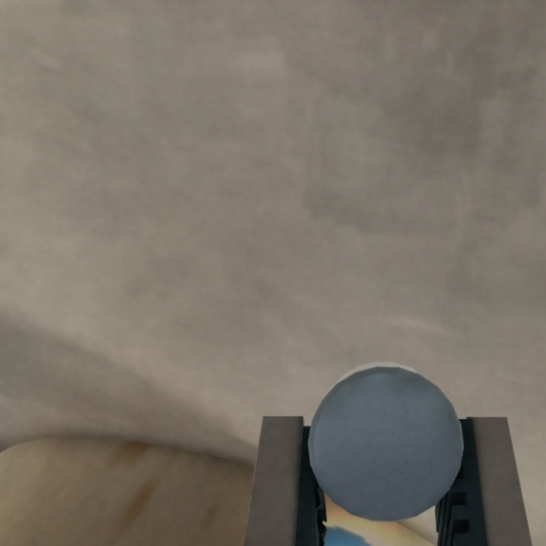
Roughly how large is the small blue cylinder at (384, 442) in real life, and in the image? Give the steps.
Actual size: about 2.1 cm
Edges: (321, 399), (450, 488)
Apparent size = sqrt((450 - 321)^2 + (488 - 399)^2) = 157 px
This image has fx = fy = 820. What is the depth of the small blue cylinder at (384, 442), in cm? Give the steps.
Distance from the camera = focal length * actual size / apparent size = 820 * 2.1 / 157 = 11.0 cm
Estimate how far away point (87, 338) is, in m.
0.216
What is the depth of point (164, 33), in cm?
12.8
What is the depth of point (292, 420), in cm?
11.8
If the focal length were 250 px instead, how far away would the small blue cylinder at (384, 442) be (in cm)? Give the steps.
Distance from the camera = focal length * actual size / apparent size = 250 * 2.1 / 157 = 3.3 cm
